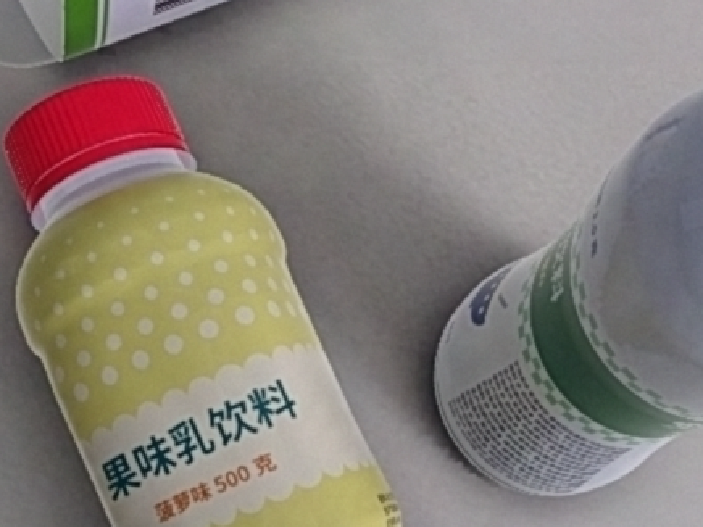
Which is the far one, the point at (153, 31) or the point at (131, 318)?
The point at (153, 31)
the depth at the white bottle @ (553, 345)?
26.8 centimeters
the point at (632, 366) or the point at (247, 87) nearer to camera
The point at (632, 366)
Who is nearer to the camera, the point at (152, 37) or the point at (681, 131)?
The point at (681, 131)
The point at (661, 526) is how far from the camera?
34.2 centimeters
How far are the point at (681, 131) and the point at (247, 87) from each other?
16.4 centimeters
